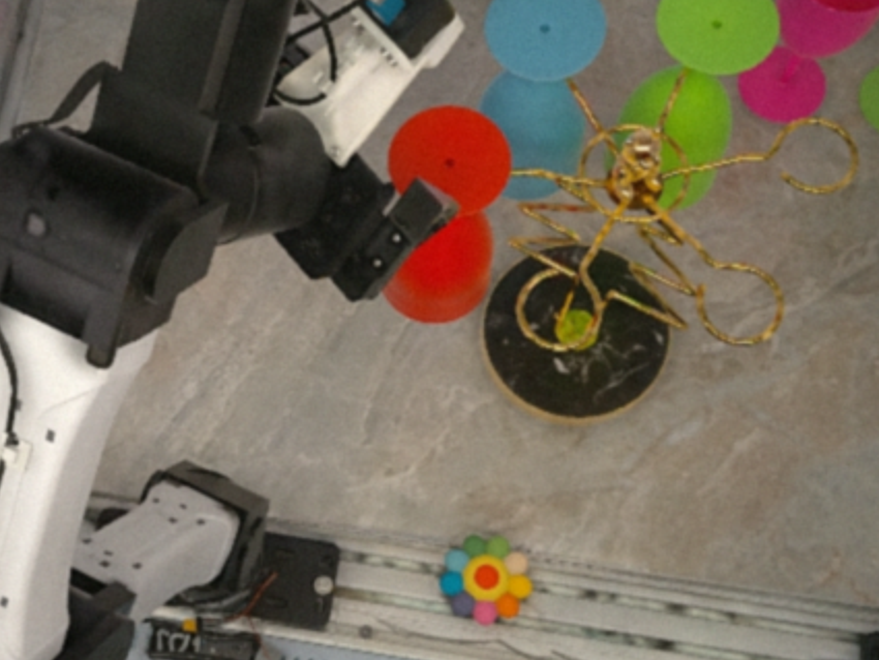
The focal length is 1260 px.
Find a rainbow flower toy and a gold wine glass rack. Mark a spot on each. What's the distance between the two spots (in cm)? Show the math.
Rainbow flower toy: pixel (472, 570), depth ≈ 99.5 cm
Gold wine glass rack: pixel (538, 325), depth ≈ 103.8 cm
Difference across the image ≈ 20.7 cm
Depth difference = 103.8 - 99.5 = 4.3 cm
Total distance = sqrt(difference across the image^2 + depth difference^2) = sqrt(20.7^2 + 4.3^2) = 21.1 cm
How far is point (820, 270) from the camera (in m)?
1.057
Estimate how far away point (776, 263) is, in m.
1.061
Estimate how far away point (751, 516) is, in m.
1.009
